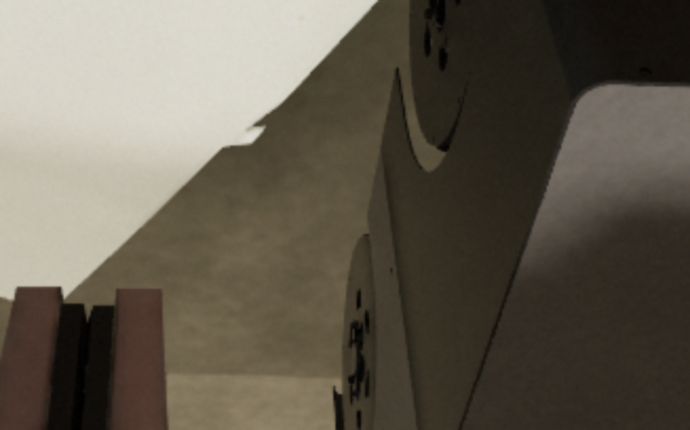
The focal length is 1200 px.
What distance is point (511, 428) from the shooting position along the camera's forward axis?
555mm

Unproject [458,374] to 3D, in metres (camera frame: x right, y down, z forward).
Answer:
(0.051, 0.072, 0.555)

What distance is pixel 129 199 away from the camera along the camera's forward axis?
19.05 inches

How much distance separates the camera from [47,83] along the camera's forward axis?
436mm

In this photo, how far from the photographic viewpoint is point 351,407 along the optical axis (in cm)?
91.0

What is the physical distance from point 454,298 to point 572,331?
7.7 centimetres

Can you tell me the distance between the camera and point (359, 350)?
87.0cm

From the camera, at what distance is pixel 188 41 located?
1.388ft

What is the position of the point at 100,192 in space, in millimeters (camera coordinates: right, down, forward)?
(-99, -9, 481)

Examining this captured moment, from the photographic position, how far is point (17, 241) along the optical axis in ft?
1.652

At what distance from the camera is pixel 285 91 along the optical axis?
0.442m

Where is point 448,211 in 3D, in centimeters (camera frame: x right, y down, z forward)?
(4.9, -0.2, 58.6)

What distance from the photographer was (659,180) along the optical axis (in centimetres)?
44.0
